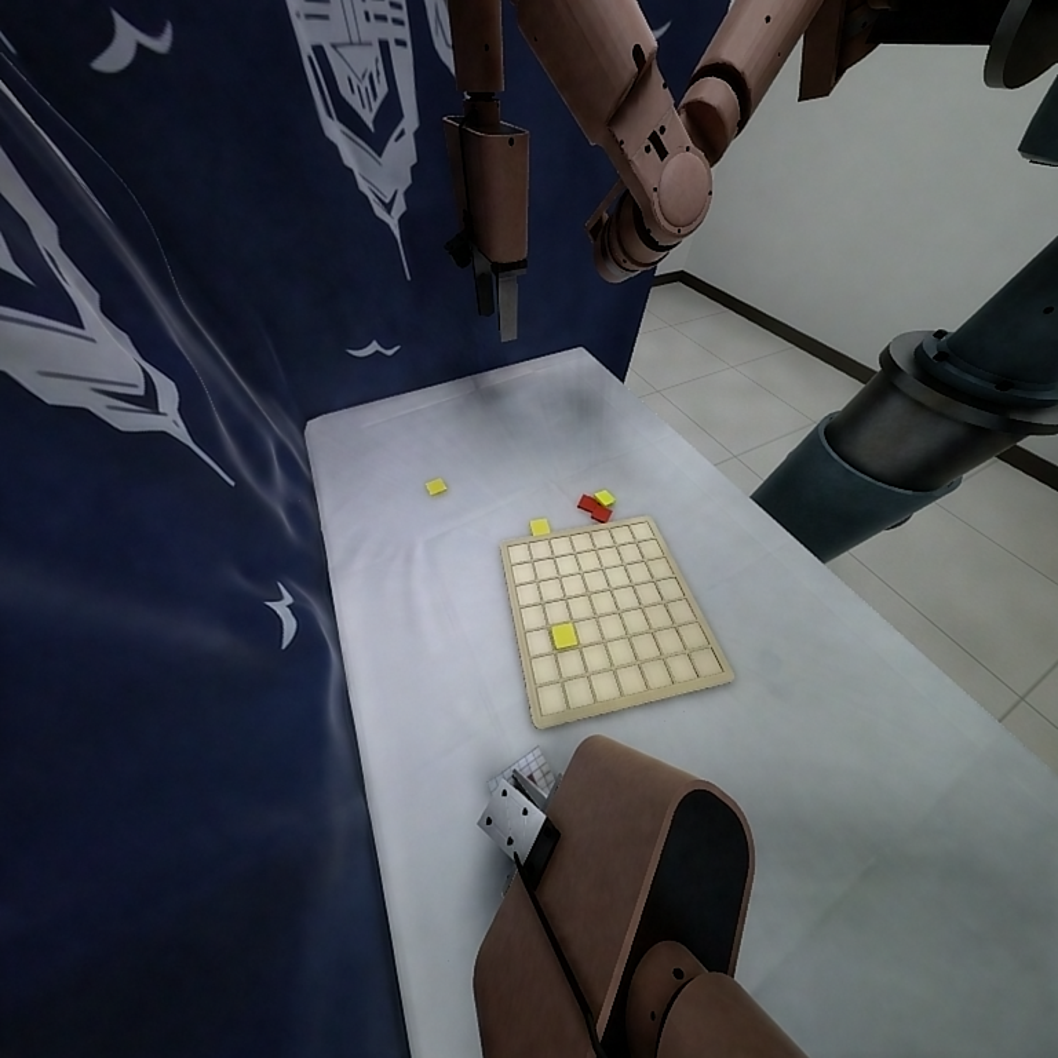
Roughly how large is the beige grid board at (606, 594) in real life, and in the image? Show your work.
True size: about 22.2 cm
Edges: (590, 526), (634, 705)
Size in pixels = sqrt((634 - 590)^2 + (705 - 526)^2) = 184 px
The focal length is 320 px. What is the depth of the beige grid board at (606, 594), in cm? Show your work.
Depth = focal length * true size / size in pixels = 320 * 22.2 / 184 = 38.6 cm
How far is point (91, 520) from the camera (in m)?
0.176
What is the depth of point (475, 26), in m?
0.272
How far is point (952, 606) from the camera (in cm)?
116.8
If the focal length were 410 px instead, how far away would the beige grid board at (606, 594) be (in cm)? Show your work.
Depth = focal length * true size / size in pixels = 410 * 22.2 / 184 = 49.5 cm
